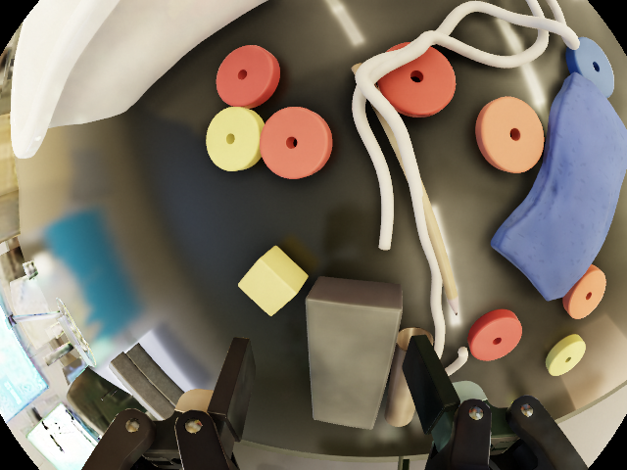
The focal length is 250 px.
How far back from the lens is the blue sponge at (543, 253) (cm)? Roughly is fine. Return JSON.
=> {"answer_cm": 9}
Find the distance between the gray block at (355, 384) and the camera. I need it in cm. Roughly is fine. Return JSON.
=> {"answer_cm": 14}
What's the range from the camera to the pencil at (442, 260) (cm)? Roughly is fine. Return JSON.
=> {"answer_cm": 12}
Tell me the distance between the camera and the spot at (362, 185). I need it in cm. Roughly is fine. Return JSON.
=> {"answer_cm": 12}
